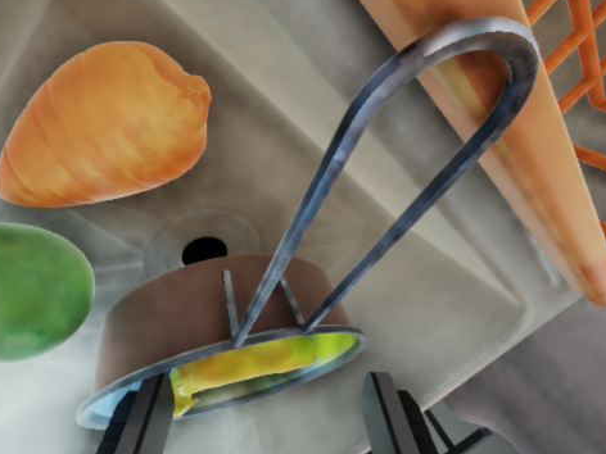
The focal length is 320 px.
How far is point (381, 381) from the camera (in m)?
0.105
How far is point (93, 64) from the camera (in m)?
0.061
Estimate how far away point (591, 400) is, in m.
0.156
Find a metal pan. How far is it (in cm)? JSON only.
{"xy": [252, 287], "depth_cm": 8.8}
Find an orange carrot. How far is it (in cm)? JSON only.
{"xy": [141, 92], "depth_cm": 6.1}
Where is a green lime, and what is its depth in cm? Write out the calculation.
Pixel: (30, 313)
Edges: (8, 364), (13, 223)
Apparent span = sqrt((13 - 8)^2 + (364 - 223)^2) = 141 px
Real span ≈ 3.5 cm
Distance = focal length * real span / apparent span = 320 * 3.5 / 141 = 7.9 cm
